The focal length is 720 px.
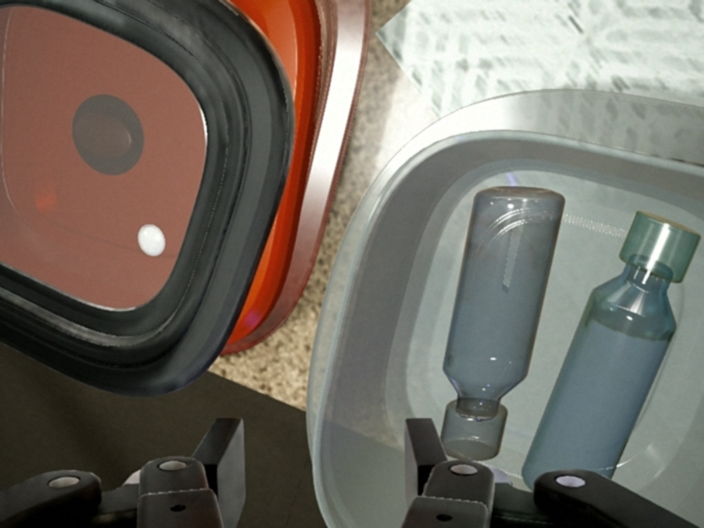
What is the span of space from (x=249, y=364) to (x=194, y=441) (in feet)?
3.692

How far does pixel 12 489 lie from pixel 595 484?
0.337 ft

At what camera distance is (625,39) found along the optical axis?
0.888 feet

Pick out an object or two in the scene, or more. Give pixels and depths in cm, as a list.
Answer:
- small clear bottle (500, 247): 26.6 cm

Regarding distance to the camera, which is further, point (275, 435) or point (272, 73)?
point (275, 435)

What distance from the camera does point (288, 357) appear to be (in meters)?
0.337

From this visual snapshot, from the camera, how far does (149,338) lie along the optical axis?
282 mm

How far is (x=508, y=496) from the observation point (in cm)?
13.5

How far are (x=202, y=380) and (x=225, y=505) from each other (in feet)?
4.111

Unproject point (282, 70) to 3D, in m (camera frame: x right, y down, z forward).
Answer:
(-0.024, -0.067, 0.249)

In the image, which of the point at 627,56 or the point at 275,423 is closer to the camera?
the point at 627,56

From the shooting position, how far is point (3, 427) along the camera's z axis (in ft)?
4.981

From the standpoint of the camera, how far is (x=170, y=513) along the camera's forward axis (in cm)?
10.5

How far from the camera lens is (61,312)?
29.9cm

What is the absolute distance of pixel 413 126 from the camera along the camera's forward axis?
0.300 metres

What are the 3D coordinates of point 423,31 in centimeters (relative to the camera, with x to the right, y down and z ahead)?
(2.9, -9.3, 29.0)

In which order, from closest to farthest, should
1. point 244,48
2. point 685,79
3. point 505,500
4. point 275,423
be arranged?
1. point 505,500
2. point 244,48
3. point 685,79
4. point 275,423

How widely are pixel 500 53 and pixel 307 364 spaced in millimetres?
160
